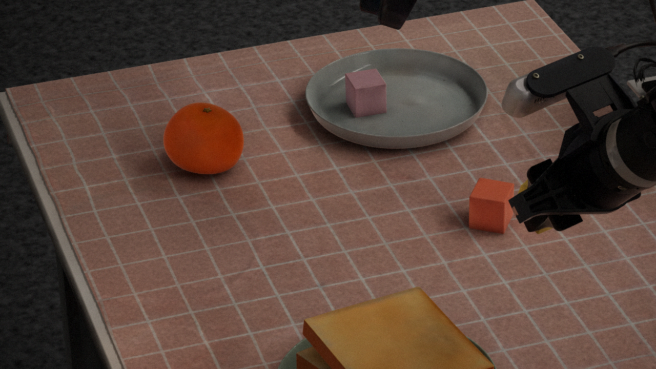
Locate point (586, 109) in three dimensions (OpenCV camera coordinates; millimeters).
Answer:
(190, -55, 1570)

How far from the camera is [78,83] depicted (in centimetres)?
220.0

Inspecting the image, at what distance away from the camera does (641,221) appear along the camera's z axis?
1.958 m

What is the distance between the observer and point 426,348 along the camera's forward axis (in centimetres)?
169.3

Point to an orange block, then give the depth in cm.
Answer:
(488,208), 193.4 cm

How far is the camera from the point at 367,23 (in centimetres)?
392.7

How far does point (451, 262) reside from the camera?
1.906m

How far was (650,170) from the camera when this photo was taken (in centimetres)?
152.1

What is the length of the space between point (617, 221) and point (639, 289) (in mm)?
112

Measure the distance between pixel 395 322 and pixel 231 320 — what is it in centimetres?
18.1

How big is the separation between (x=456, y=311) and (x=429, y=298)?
0.323 feet

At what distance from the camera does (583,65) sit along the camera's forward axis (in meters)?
1.590

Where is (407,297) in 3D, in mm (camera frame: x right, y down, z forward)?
(65, 92, 1747)

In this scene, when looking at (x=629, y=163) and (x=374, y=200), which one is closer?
(x=629, y=163)

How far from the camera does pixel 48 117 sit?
7.024 ft

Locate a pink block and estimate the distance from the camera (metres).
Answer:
(359,98), 2.112 metres

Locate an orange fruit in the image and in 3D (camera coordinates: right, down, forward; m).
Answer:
[199,143], at (-0.121, -0.039, 2.008)

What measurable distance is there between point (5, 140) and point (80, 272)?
1.717 metres

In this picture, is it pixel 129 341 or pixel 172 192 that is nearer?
pixel 129 341

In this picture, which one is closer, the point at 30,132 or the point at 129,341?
the point at 129,341

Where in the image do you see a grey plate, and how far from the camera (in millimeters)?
(444, 110), 2131 millimeters
